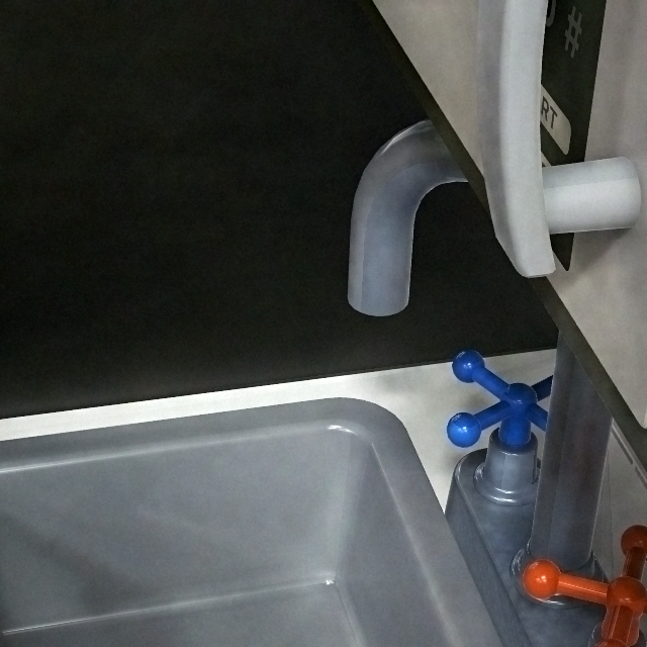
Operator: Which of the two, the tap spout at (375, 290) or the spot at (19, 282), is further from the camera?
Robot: The spot at (19, 282)
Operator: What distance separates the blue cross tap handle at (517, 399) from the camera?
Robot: 536 millimeters
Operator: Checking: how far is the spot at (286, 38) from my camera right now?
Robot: 554 millimeters
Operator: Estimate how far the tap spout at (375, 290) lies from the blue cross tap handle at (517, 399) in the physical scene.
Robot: 68 millimeters
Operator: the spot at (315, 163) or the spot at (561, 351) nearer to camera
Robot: The spot at (561, 351)
